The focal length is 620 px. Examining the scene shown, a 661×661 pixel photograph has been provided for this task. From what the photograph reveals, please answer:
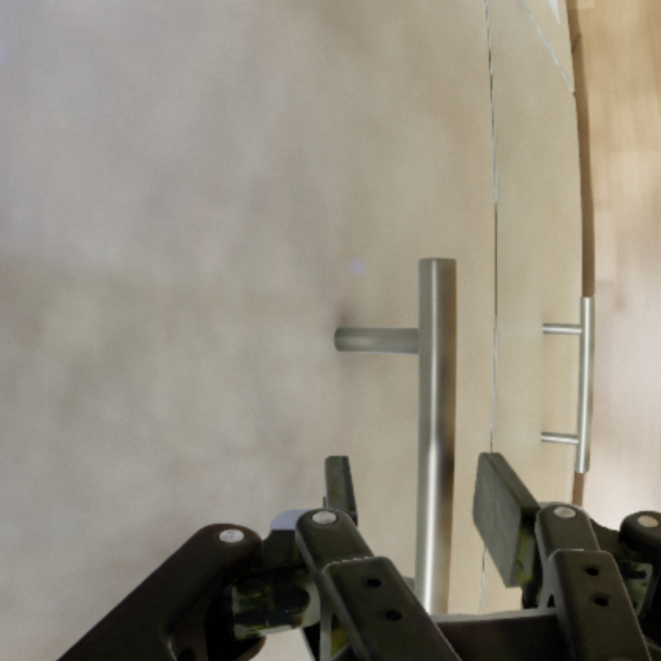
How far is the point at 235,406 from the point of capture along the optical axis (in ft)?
0.500

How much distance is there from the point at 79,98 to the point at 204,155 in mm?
37

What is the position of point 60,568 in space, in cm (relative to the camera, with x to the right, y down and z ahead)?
(-5.3, 4.5, 10.6)

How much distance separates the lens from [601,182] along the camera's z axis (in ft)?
2.209

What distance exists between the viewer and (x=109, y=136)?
0.387ft

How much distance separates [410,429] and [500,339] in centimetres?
12.6

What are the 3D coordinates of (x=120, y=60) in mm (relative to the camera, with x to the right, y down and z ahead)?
(-44, -59, 119)

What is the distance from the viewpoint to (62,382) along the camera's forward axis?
0.109 m

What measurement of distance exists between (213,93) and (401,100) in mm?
109

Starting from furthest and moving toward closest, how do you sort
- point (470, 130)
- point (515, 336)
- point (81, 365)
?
point (515, 336), point (470, 130), point (81, 365)

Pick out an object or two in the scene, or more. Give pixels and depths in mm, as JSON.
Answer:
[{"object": "drawer", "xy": [557, 401], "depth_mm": 491}]

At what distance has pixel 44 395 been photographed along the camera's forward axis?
106 mm

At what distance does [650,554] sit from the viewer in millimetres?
109

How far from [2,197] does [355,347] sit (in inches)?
4.55

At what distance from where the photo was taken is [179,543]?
0.134 m

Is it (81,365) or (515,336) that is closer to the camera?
(81,365)

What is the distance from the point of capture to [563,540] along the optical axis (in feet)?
0.361

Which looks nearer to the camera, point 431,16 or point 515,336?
point 431,16
